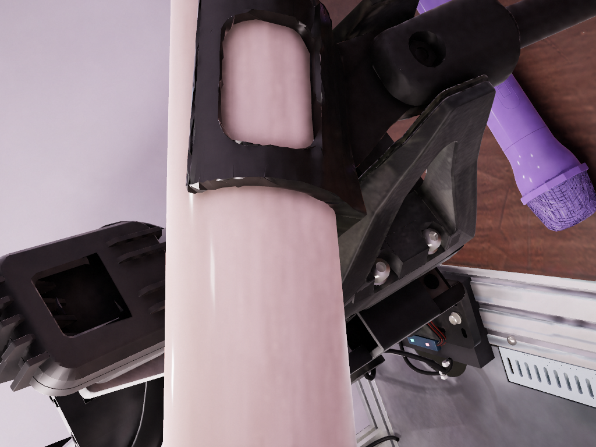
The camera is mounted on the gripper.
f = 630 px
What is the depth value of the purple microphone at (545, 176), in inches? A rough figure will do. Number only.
17
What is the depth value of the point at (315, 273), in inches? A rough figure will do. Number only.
4
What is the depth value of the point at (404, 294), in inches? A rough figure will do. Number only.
8
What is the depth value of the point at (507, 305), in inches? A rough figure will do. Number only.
23
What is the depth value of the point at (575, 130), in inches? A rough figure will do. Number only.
18
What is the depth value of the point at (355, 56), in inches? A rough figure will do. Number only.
6
